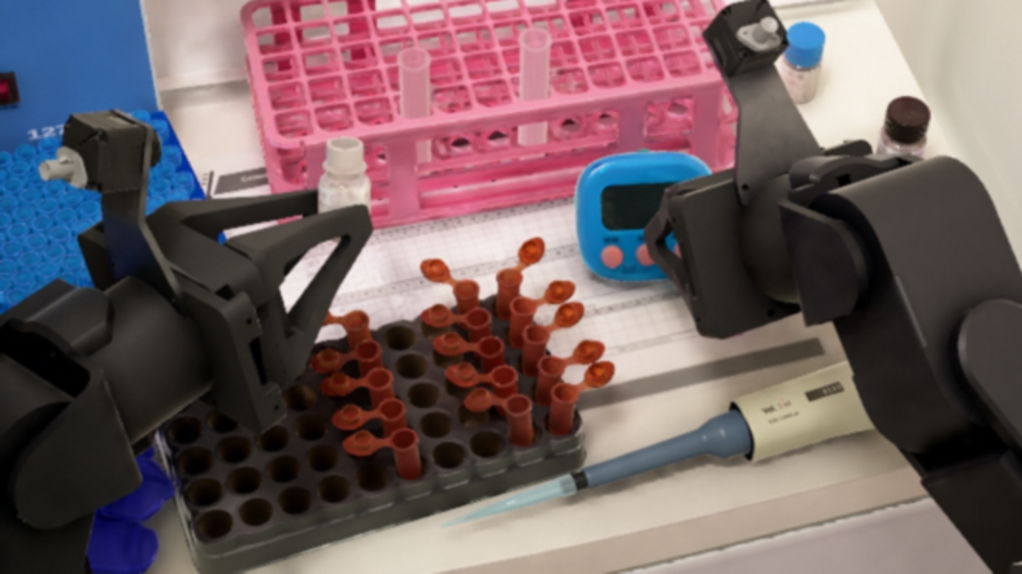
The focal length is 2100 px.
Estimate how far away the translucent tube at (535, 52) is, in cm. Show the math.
Real span ≈ 3.7 cm
Edge pixels: (535, 27), (535, 98)
Apparent span = 98 − 27 = 71 px
Depth = focal length × real span / apparent span = 2100 × 3.7 / 71 = 109.4 cm
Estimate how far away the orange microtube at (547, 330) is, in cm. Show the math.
Real span ≈ 3.6 cm
Edge pixels: (522, 363), (569, 302)
Apparent span = √((569 − 522)² + (363 − 302)²) = 77 px
Depth = focal length × real span / apparent span = 2100 × 3.6 / 77 = 98.2 cm
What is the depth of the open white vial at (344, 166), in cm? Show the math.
Real span ≈ 3.1 cm
Edge pixels: (344, 136), (344, 206)
Apparent span = 206 − 136 = 70 px
Depth = focal length × real span / apparent span = 2100 × 3.1 / 70 = 93.0 cm
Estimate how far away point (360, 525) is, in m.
0.948
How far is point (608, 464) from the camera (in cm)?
96.4
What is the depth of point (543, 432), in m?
0.965
